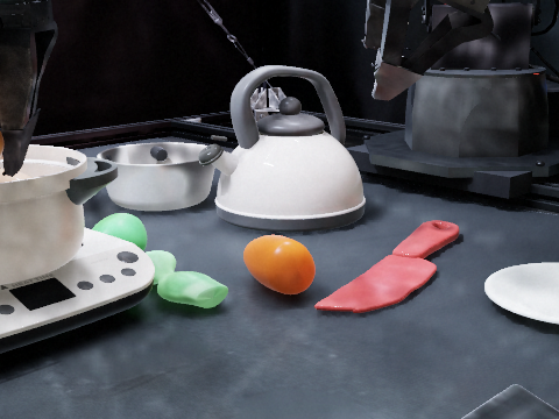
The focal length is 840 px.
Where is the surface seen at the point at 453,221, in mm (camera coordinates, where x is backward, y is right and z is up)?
(-669, 139, -10)

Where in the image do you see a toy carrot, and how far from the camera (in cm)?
(264,261), 49.8 cm

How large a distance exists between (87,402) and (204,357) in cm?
6.7

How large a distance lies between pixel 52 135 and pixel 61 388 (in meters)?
0.627

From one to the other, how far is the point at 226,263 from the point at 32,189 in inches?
7.20

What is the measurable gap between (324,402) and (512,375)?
0.313 feet

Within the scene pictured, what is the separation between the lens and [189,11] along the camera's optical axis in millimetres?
1091

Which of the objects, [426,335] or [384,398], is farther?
[426,335]

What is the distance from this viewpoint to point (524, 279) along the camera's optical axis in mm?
518

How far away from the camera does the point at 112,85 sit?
40.60 inches

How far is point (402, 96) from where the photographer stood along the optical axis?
3.549ft

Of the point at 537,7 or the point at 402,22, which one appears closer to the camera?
the point at 402,22

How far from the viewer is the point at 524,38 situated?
759 millimetres

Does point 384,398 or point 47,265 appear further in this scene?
point 47,265

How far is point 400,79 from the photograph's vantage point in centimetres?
45.2

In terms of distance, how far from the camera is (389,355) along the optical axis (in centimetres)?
42.5

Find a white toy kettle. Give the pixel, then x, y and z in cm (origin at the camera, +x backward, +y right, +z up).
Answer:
[285, 189], at (-63.3, 0.5, 1.5)

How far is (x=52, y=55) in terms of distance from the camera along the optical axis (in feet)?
3.181

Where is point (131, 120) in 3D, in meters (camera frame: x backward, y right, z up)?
(-1.064, -0.189, 0.113)
